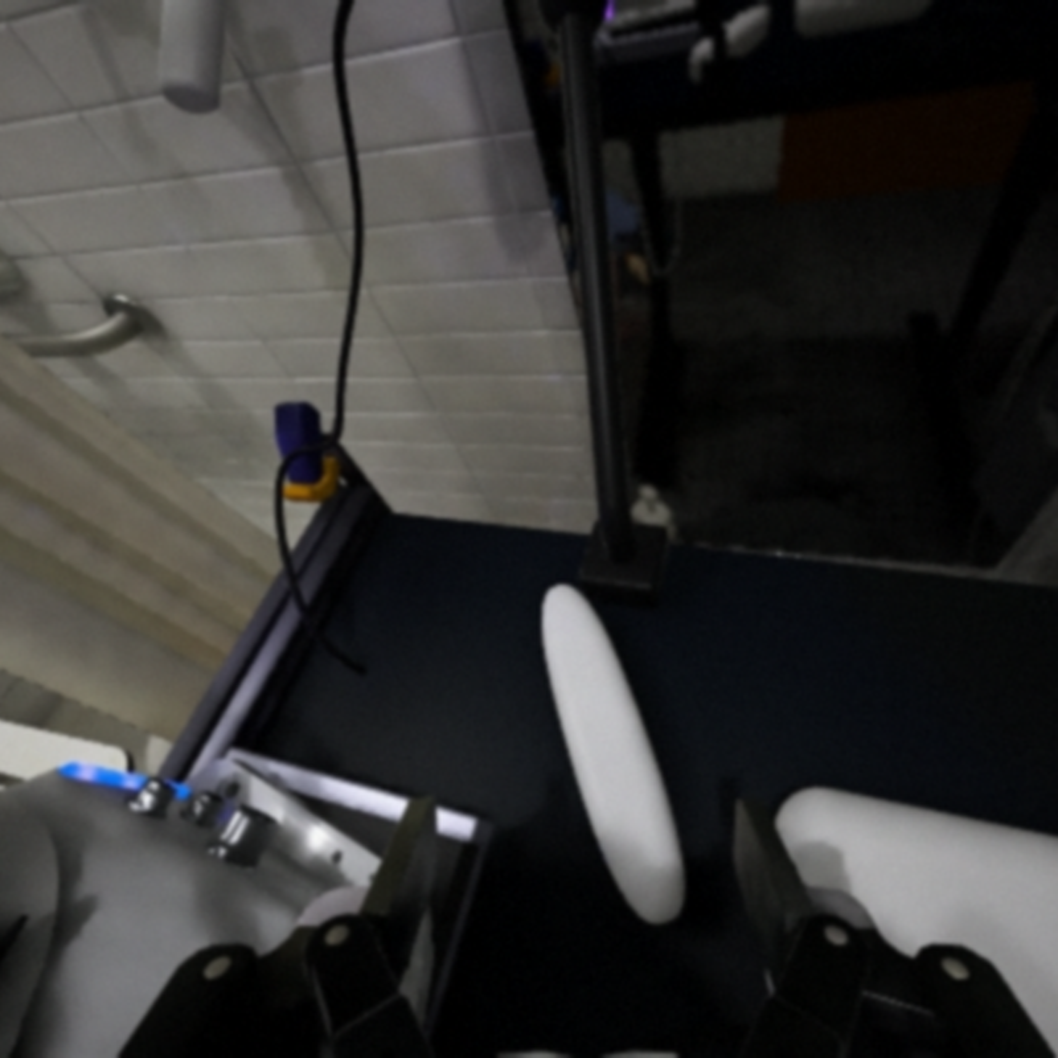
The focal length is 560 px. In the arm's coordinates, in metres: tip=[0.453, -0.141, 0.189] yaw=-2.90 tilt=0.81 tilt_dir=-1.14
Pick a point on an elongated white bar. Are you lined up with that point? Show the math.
Elongated white bar: pixel (628, 763)
Spot straight below the gripper: (633, 843)
Gap right in the picture ≈ -0.001 m
Gap up in the picture ≈ 0.035 m
Picture right, in the arm's axes = (cos(yaw), sin(yaw)) = (cos(-2.90), sin(-2.90)) = (-0.971, -0.239)
Picture up, in the arm's axes = (-sin(yaw), cos(yaw)) = (0.239, -0.971)
Move = gap right × picture right + gap up × picture up = -0.001 × (-0.971, -0.239) + 0.035 × (0.239, -0.971) = (0.009, -0.034) m
Goal = tip + move = (0.453, -0.141) + (0.009, -0.034) = (0.462, -0.175) m
Distance to move = √(0.009² + (-0.034)²) = 0.035 m
Lined up (within 0.02 m)? 0.035 ≥ 0.02, so no
